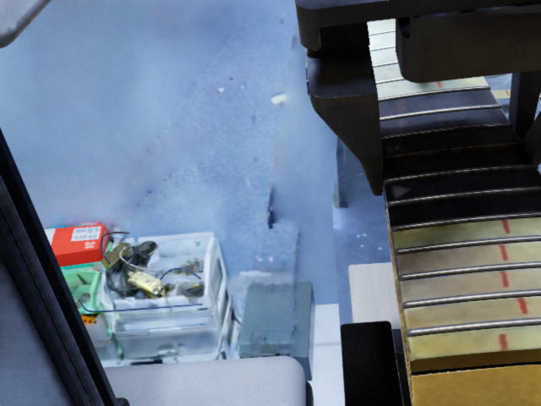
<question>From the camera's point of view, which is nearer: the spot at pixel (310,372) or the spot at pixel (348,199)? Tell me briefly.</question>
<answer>the spot at pixel (348,199)</answer>
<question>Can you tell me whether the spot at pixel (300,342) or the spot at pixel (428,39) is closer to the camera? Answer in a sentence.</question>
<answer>That's the spot at pixel (428,39).</answer>
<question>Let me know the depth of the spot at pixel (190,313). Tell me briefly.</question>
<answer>Depth: 53.2 inches.</answer>
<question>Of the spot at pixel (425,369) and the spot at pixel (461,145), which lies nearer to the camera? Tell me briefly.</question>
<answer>Closer: the spot at pixel (425,369)</answer>
